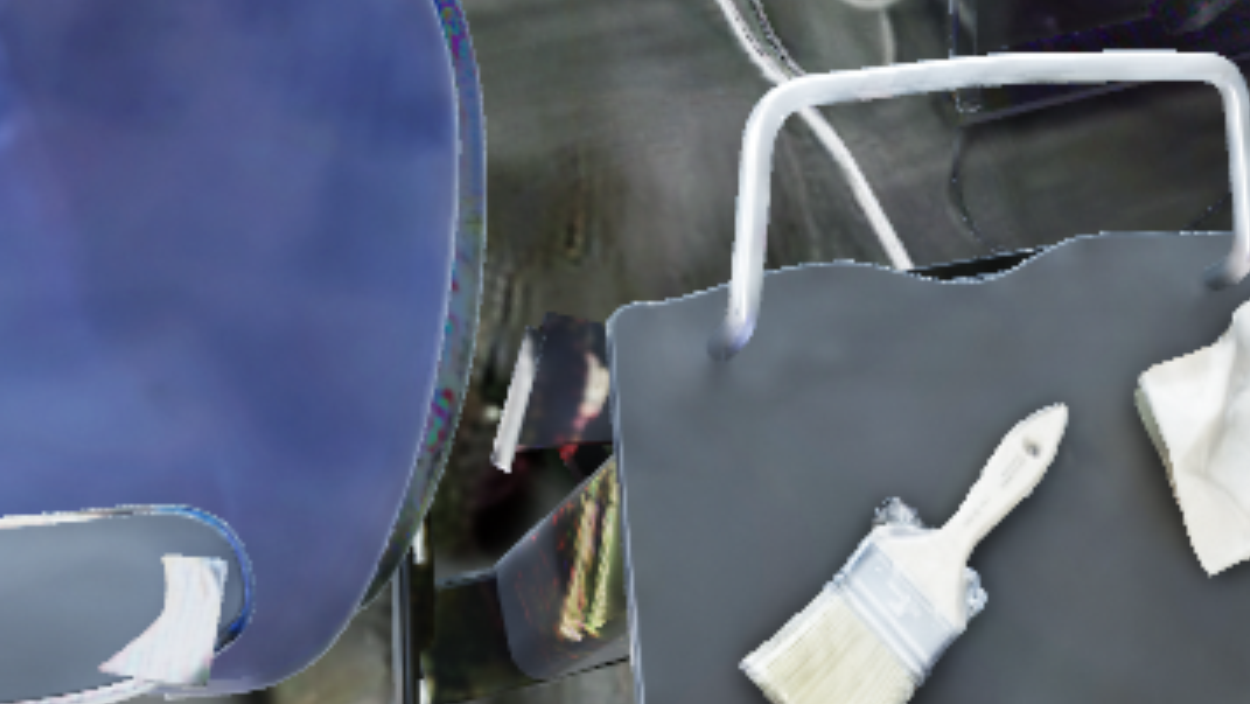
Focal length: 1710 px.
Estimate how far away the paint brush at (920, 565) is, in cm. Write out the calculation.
Actual size ≈ 6.2 cm
Endpoints: (872, 522), (976, 615)
Apparent size = √((976 - 872)² + (615 - 522)²) = 140 px
Distance from the camera = focal length · actual size / apparent size = 1710 · 6.2 / 140 = 75.7 cm
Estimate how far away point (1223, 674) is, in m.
0.806
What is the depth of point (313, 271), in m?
0.939
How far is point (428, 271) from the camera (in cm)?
95.8
